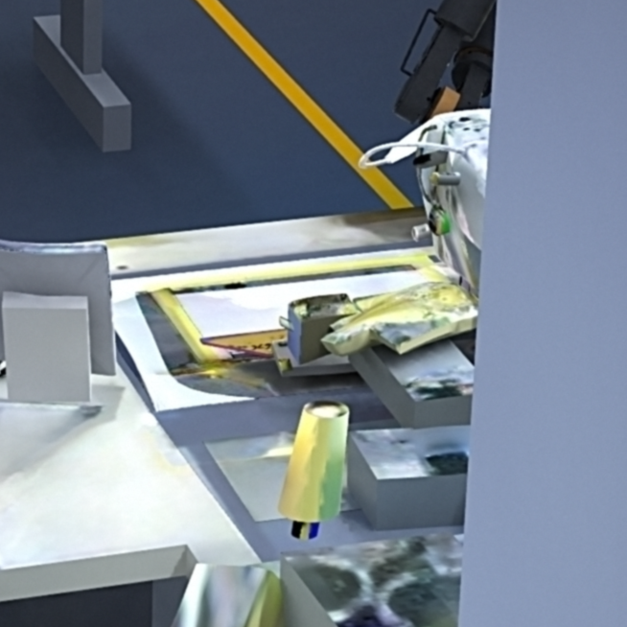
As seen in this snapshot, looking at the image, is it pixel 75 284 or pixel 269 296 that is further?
pixel 269 296

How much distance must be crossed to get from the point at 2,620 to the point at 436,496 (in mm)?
1116

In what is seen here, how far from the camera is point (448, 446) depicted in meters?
3.79

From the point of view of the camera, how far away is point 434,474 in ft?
12.23

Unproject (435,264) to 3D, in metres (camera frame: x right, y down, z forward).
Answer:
(0.163, -0.066, 4.418)

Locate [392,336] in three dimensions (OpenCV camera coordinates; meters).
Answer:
(0.093, 0.028, 3.877)

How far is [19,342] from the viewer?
392.1cm

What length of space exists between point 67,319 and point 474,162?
1.747ft

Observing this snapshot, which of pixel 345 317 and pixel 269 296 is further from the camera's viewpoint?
pixel 269 296

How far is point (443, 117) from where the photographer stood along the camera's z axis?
162.47 inches

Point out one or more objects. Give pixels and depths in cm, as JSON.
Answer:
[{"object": "display screen", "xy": [36, 282], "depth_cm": 388.1}]

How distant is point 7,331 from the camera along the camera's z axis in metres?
3.91

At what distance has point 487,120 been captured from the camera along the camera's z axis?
13.504ft

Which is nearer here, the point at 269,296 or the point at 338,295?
the point at 338,295

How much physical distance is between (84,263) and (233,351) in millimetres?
352

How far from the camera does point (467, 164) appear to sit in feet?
13.17

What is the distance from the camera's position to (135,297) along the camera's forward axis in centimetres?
428.3

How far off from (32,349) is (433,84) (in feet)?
2.45
